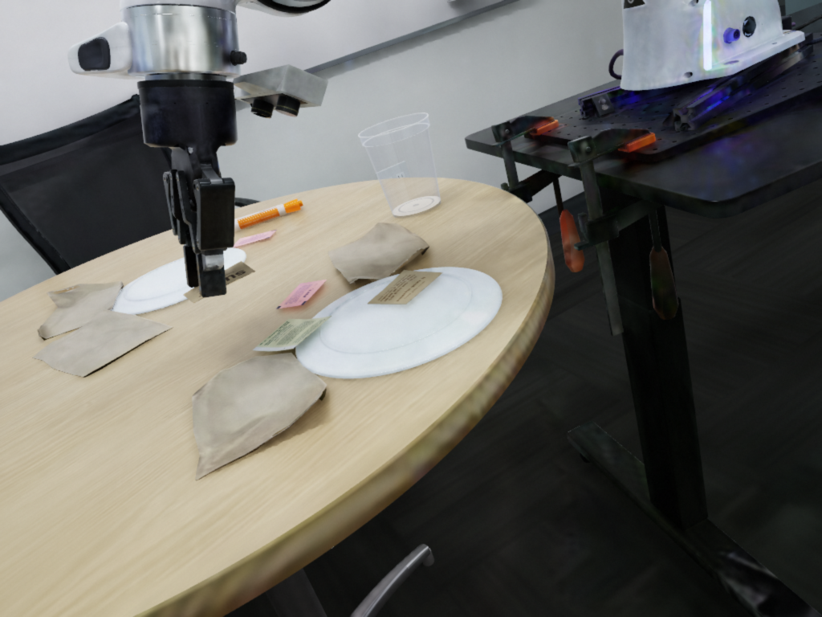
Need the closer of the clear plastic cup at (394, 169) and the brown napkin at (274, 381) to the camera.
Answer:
Looking at the clear plastic cup at (394, 169) and the brown napkin at (274, 381), the camera sits closer to the brown napkin.
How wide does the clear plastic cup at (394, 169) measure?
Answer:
To fit around the clear plastic cup at (394, 169), the fingers should spread 75 mm.
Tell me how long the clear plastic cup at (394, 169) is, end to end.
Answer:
Based on the photo, the length of the clear plastic cup at (394, 169) is estimated at 138 mm.
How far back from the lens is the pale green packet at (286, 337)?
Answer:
The distance from the camera to the pale green packet at (286, 337) is 593 mm.
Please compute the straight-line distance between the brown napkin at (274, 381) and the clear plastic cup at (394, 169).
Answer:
The brown napkin at (274, 381) and the clear plastic cup at (394, 169) are 362 mm apart.
